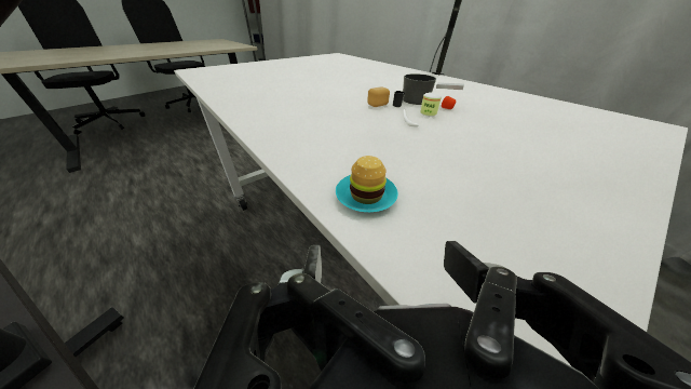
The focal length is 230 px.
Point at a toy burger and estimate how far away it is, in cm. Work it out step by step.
Location: (364, 172)
Opposite edges: (368, 155), (368, 204)
Apparent span = 204 - 155 = 49 px
Real span ≈ 6.9 cm
Depth = focal length · real span / apparent span = 230 · 6.9 / 49 = 32.4 cm
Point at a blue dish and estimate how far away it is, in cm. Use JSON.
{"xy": [392, 192], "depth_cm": 34.9}
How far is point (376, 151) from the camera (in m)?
0.468
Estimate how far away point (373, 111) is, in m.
0.649
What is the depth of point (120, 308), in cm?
100.3
